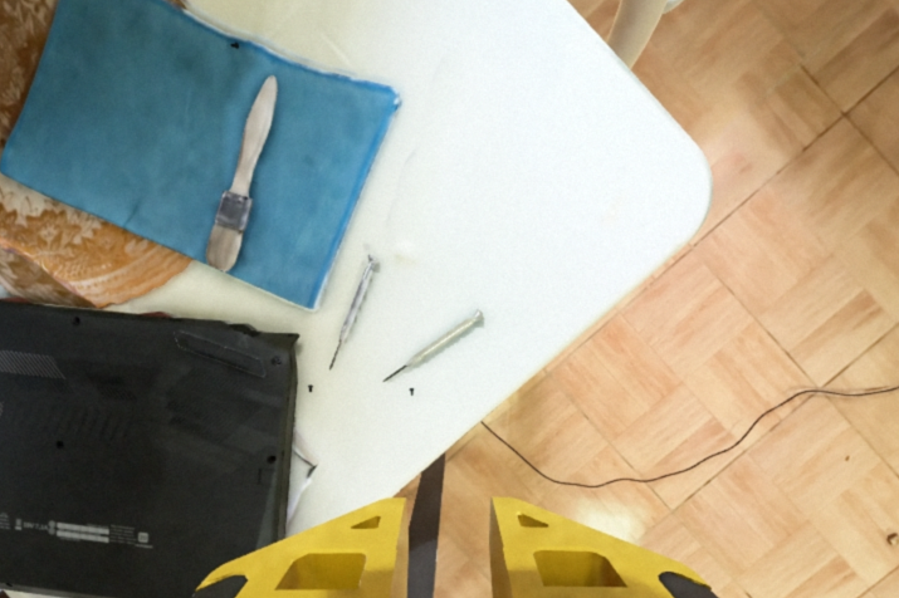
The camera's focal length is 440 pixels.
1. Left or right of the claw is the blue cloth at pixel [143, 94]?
left
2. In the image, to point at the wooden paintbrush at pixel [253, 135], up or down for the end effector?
up
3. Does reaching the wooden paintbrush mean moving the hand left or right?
left
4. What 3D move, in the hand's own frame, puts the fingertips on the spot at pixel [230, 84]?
left 0.177m, then up 0.106m, then forward 0.352m
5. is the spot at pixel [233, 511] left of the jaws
yes
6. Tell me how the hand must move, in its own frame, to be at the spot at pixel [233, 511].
left 0.171m, then down 0.212m, then forward 0.199m
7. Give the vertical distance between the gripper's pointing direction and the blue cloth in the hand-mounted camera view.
up 0.099m
